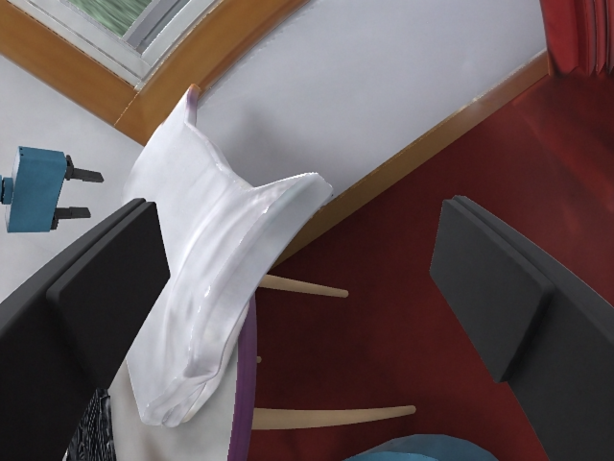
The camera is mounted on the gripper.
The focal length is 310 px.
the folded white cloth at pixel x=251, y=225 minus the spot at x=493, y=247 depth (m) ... 0.13
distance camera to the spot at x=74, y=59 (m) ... 0.52
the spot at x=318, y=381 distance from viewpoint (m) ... 1.01
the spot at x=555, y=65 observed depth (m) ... 0.78
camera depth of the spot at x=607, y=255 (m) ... 0.59
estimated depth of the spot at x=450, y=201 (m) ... 0.07
